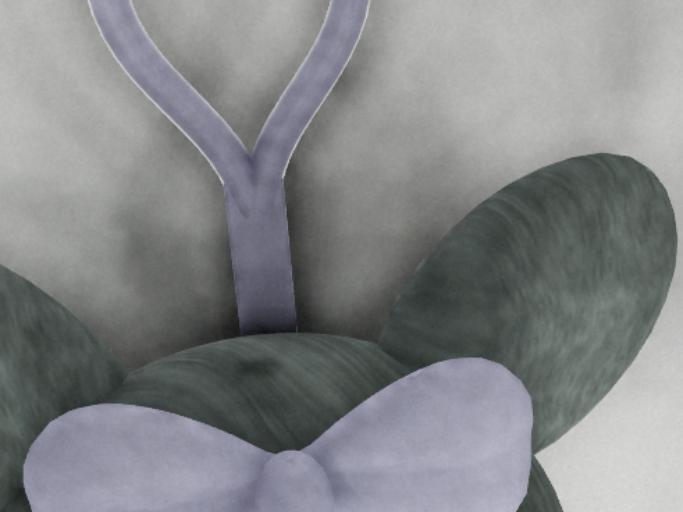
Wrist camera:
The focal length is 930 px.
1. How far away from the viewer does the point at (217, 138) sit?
90 mm
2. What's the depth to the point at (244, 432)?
79 mm
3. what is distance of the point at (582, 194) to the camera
85 mm
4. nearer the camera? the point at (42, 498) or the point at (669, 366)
the point at (42, 498)
